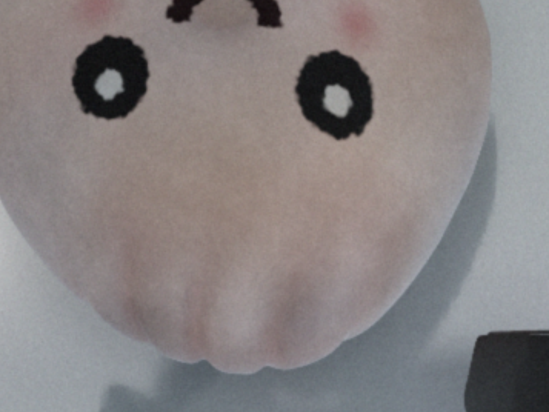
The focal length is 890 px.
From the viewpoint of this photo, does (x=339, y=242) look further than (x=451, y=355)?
No

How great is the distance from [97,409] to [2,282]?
33 millimetres

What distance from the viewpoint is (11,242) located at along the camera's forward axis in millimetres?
183

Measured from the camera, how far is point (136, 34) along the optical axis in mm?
119

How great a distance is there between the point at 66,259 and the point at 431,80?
59 millimetres

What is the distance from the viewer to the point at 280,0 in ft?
0.40

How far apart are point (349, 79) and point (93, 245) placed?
4.2 centimetres

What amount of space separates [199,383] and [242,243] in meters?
0.07

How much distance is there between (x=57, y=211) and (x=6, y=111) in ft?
0.05

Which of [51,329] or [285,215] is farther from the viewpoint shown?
[51,329]

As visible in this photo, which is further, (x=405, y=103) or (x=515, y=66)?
(x=515, y=66)

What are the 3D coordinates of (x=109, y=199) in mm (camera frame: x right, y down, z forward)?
(-22, -1, 120)

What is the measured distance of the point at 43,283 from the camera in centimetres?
18.2

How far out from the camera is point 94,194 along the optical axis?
0.397 ft

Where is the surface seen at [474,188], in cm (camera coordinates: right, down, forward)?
(4.2, -0.4, 19.3)

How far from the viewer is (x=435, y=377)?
7.35 inches

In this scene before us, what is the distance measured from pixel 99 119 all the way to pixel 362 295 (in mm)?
44

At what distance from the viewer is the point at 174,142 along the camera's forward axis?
4.60 inches

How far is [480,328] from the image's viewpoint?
0.620ft

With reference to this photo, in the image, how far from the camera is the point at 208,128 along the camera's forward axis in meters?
0.12

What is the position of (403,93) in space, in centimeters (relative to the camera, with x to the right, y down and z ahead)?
(1.8, -1.6, 12.6)
